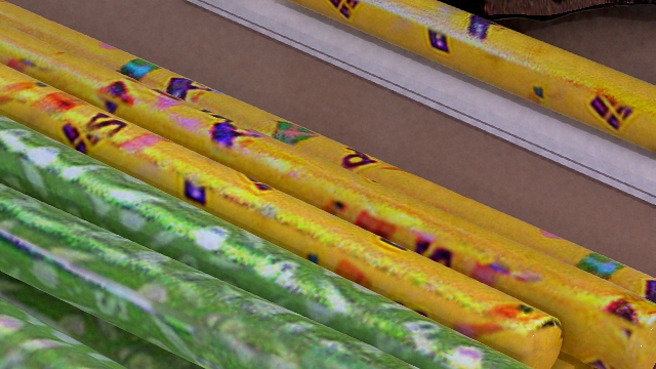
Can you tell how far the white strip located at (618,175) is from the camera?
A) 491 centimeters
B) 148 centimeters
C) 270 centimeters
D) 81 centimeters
D
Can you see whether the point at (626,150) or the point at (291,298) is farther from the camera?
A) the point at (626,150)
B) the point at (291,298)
A
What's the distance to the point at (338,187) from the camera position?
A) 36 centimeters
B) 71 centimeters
B
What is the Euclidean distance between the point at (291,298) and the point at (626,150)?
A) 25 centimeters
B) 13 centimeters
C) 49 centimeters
A
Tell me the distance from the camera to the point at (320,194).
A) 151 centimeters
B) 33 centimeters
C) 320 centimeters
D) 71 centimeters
D
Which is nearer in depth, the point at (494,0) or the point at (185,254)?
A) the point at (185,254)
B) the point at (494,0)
A
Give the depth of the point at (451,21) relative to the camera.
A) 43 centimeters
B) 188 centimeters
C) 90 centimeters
C
